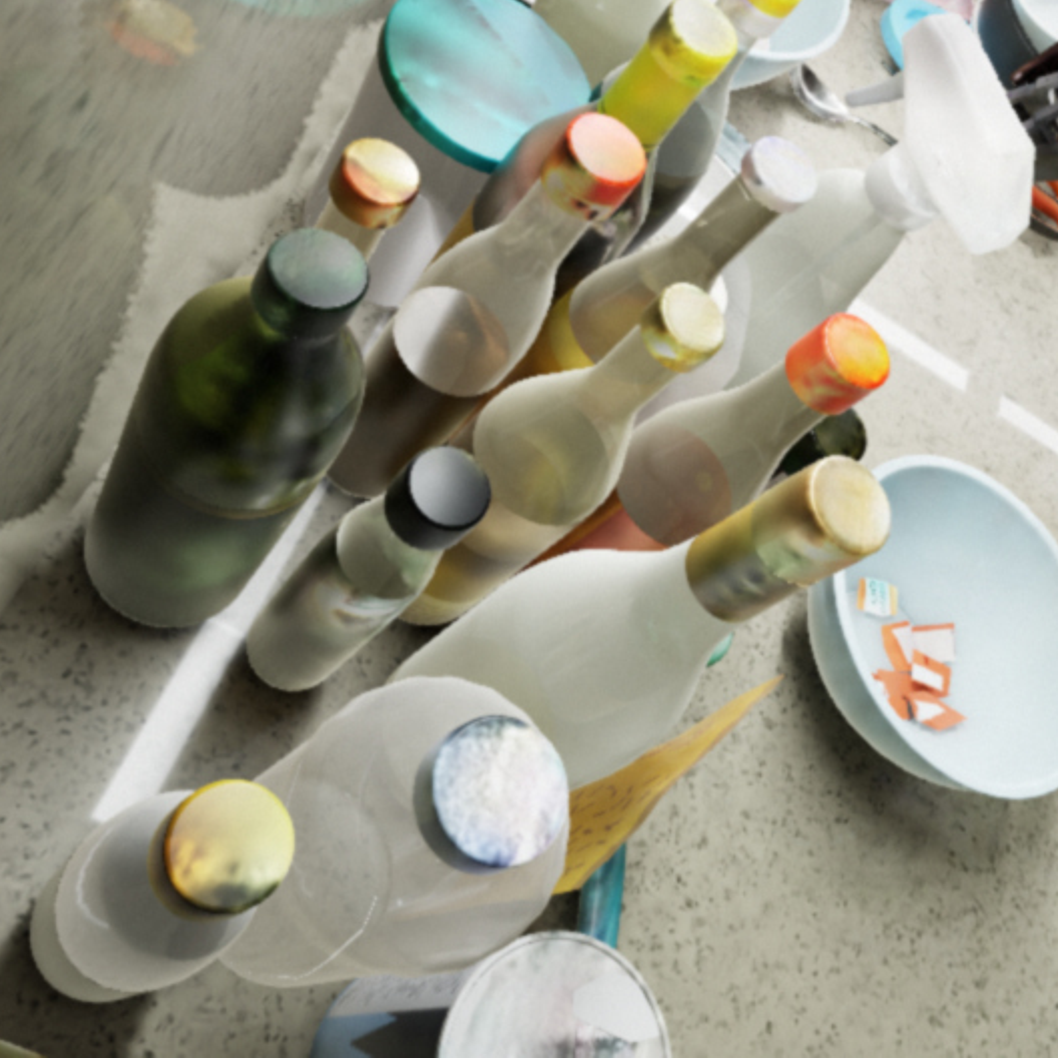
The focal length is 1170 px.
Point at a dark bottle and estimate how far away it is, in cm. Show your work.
Location: (271, 349)
Edge pixels: (140, 379), (326, 472)
Size in pixels = sqrt((326 - 140)^2 + (472 - 379)^2) = 208 px
Physical size: about 6.6 cm
Distance from the camera = focal length * physical size / size in pixels = 1170 * 6.6 / 208 = 37.1 cm
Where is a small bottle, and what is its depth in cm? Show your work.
Location: (375, 542)
Edge pixels: (330, 531), (406, 606)
Size in pixels = sqrt((406 - 330)^2 + (606 - 531)^2) = 107 px
Physical size: about 3.8 cm
Distance from the camera = focal length * physical size / size in pixels = 1170 * 3.8 / 107 = 41.6 cm
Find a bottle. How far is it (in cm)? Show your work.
Location: (409, 371)
Edge pixels: (433, 263), (527, 348)
Size in pixels = sqrt((527 - 433)^2 + (348 - 263)^2) = 127 px
Physical size: about 4.9 cm
Distance from the camera = focal length * physical size / size in pixels = 1170 * 4.9 / 127 = 45.1 cm
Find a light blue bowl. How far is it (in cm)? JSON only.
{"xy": [996, 616], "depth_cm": 69.1}
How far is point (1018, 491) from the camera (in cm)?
80.4
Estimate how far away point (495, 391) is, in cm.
54.1
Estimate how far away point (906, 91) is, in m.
0.481
